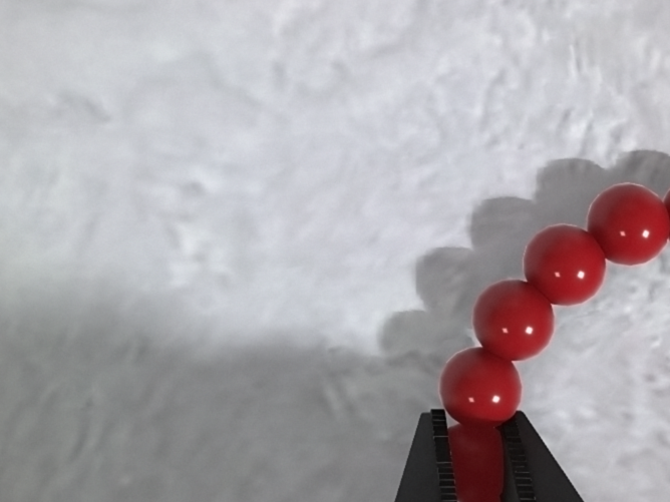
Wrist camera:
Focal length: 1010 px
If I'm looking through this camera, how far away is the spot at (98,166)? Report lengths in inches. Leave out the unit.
4.9
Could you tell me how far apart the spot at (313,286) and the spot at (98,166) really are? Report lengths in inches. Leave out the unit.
1.2
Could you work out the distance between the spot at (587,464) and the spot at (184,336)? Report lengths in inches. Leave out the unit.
2.1
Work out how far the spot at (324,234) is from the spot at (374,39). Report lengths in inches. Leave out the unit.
1.0
